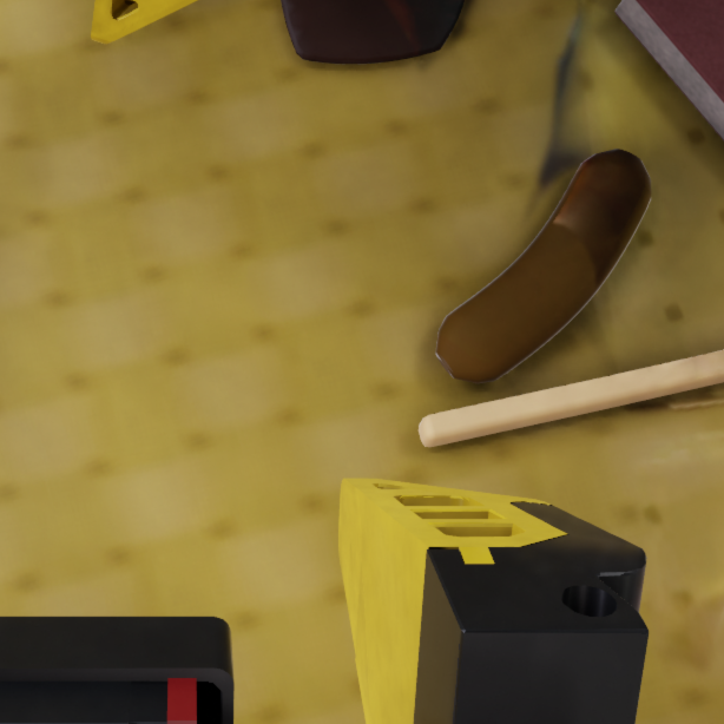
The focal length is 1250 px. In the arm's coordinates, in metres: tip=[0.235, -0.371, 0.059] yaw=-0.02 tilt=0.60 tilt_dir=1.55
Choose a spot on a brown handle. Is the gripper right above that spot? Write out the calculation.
Brown handle: pixel (525, 315)
Going straight down, the gripper lands at: (149, 538)
Gap right in the picture ≈ 0.091 m
Gap up in the picture ≈ 0.053 m
Picture right, in the arm's axes = (cos(yaw), sin(yaw)) = (cos(-0.02), sin(-0.02)) = (1.000, -0.020)
Picture up, in the arm's axes = (-sin(yaw), cos(yaw)) = (0.020, 1.000)
Move = gap right · picture right + gap up · picture up = 0.091 · (1.000, -0.020) + 0.053 · (0.020, 1.000) = (0.092, 0.051) m
Target = tip + move = (0.235, -0.371) + (0.092, 0.051) = (0.327, -0.320) m
Distance to move = √(0.092² + 0.051²) = 0.105 m
Lined up (within 0.02 m)? 0.105 ≥ 0.02, so no
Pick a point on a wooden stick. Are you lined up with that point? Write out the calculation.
Wooden stick: pixel (600, 387)
Going straight down, the gripper lands at: (149, 538)
Gap right in the picture ≈ 0.109 m
Gap up in the picture ≈ 0.035 m
Picture right, in the arm's axes = (cos(yaw), sin(yaw)) = (cos(-0.02), sin(-0.02)) = (1.000, -0.020)
Picture up, in the arm's axes = (-sin(yaw), cos(yaw)) = (0.020, 1.000)
Move = gap right · picture right + gap up · picture up = 0.109 · (1.000, -0.020) + 0.035 · (0.020, 1.000) = (0.110, 0.033) m
Target = tip + move = (0.235, -0.371) + (0.110, 0.033) = (0.345, -0.338) m
Distance to move = √(0.110² + 0.033²) = 0.115 m
Lined up (within 0.02 m)? 0.115 ≥ 0.02, so no
